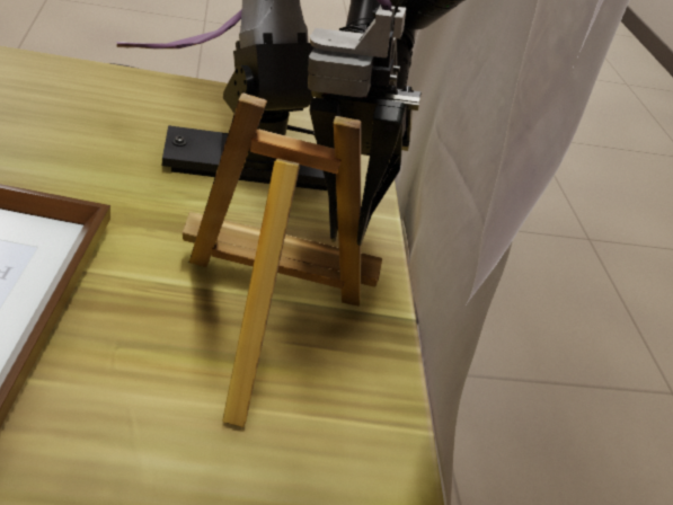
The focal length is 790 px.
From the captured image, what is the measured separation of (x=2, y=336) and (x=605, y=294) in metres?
1.82

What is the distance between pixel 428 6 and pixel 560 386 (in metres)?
1.43

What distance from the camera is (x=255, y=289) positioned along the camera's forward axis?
1.926 feet

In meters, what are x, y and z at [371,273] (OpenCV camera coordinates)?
(0.032, 0.019, 0.733)

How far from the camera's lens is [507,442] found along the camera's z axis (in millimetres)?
1665

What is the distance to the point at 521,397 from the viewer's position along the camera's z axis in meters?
1.78

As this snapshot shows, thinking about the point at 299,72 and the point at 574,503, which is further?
the point at 574,503

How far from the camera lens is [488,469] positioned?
1597 mm

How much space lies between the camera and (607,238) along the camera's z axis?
238.5 centimetres

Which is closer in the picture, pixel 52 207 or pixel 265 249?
pixel 265 249

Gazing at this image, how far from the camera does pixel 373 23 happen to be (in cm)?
51.0

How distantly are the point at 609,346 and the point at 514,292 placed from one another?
26.6 centimetres

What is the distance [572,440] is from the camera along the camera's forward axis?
5.601ft

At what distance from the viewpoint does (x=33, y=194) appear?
75.4 cm

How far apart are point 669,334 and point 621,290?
177 mm

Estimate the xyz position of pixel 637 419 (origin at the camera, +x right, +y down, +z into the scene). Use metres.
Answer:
(0.676, 0.376, 1.797)

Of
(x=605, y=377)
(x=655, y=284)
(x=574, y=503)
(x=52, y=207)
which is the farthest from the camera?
(x=655, y=284)
